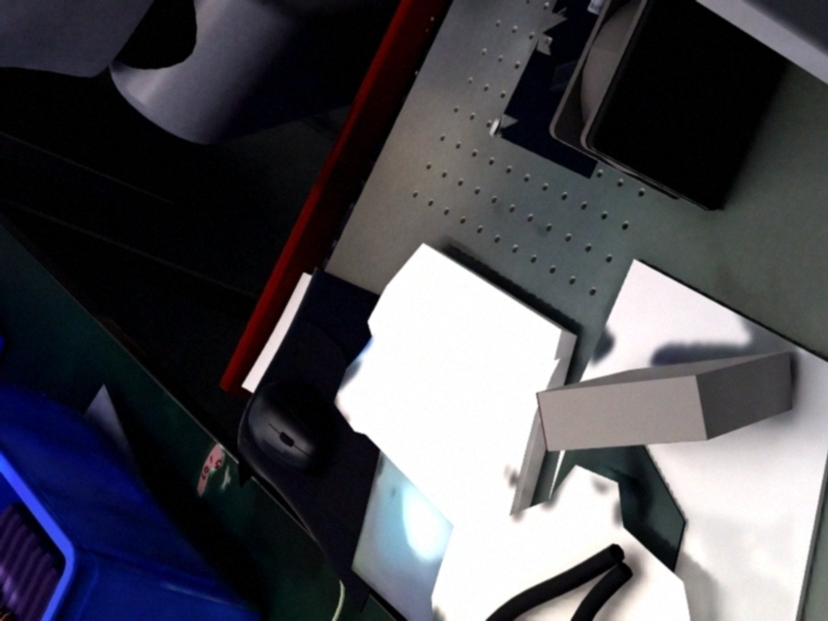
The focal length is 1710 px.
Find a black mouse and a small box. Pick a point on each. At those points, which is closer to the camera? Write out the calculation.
Black mouse: at (290, 434), depth ≈ 133.4 cm
Small box: at (627, 400), depth ≈ 98.4 cm
Depths: 98.4 < 133.4
Answer: small box
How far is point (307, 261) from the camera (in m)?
1.582
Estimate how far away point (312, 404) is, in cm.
135.8
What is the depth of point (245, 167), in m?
3.233
